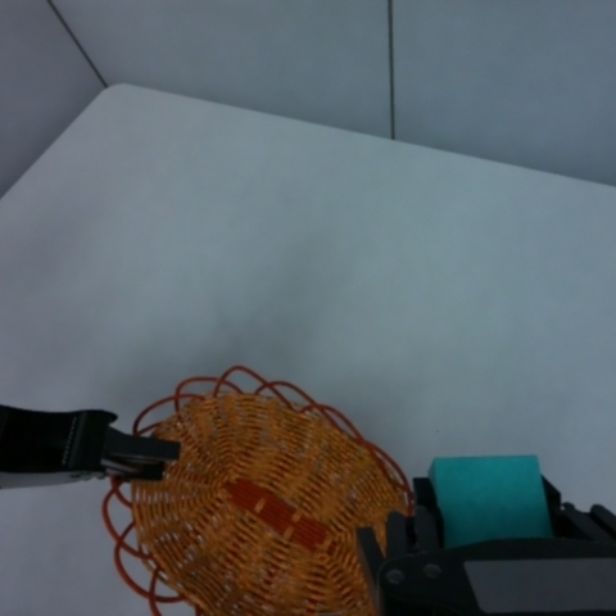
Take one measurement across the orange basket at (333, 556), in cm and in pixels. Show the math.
Real size ≈ 16.4 cm
Opposite edges: (109, 490), (410, 490)
Size in the image = 410 - 109 = 301 px
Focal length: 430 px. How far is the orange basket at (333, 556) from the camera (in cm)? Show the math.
Depth = focal length * real size / size in the image = 430 * 16.4 / 301 = 23.4 cm
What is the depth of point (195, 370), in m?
0.382
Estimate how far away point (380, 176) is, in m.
0.465
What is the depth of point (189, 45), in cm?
50.6
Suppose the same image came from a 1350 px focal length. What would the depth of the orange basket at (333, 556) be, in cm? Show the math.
Depth = focal length * real size / size in the image = 1350 * 16.4 / 301 = 73.6 cm
